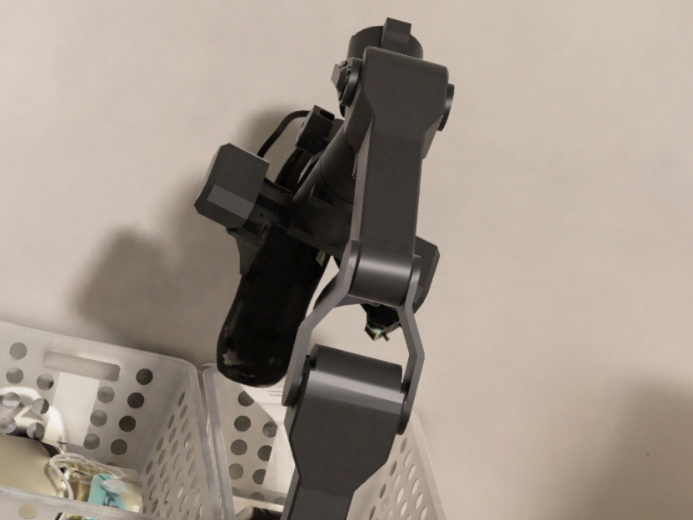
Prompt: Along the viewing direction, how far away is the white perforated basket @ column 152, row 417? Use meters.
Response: Its depth is about 2.65 metres.

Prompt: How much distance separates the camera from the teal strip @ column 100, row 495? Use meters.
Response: The depth is 2.54 metres.

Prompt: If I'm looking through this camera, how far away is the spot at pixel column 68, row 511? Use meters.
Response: Estimated at 2.38 metres.

